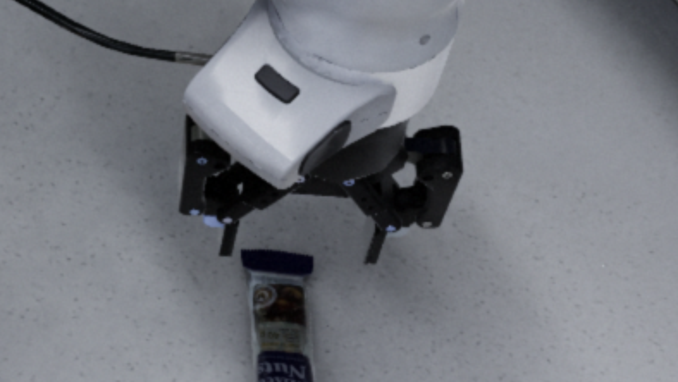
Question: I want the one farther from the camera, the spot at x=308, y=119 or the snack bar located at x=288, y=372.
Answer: snack bar located at x=288, y=372

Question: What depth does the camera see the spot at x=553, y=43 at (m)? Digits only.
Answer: 1.45

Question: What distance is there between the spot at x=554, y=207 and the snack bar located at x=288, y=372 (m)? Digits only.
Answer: 0.26

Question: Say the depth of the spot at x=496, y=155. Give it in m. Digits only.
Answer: 1.34

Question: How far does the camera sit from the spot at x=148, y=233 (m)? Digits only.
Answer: 1.24

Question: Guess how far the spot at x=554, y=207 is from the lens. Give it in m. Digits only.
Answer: 1.31

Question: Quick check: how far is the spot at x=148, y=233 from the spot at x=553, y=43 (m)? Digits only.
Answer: 0.37

